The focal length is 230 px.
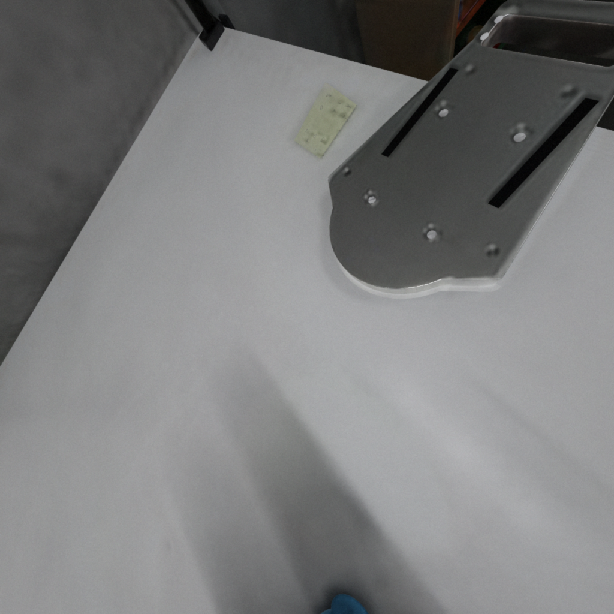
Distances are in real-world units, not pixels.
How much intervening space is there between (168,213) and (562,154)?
506 mm

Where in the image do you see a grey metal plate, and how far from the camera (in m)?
(458, 165), 0.203 m

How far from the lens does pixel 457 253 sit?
0.192m

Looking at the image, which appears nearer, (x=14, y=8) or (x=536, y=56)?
(x=536, y=56)

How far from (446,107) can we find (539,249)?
0.154 metres

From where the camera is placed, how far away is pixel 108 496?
362 millimetres

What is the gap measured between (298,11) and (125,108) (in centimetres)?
57.3

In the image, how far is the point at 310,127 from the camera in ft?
1.002

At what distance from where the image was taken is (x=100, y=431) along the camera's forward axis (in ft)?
1.309

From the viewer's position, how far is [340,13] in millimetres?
723

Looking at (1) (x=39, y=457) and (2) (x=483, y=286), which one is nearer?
(2) (x=483, y=286)

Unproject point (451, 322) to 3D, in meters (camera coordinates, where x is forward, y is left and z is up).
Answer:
(0.204, -0.128, -0.014)

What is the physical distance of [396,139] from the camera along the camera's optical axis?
0.231 meters

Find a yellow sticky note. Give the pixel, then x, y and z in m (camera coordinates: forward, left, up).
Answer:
[322,112], at (0.301, -0.021, 0.253)

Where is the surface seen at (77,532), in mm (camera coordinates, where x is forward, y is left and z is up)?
(381, 377, -370)

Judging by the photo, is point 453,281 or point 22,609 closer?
point 453,281

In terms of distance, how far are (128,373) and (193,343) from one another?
15.9 cm

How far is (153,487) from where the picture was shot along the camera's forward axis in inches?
12.77

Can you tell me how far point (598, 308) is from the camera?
16.7cm
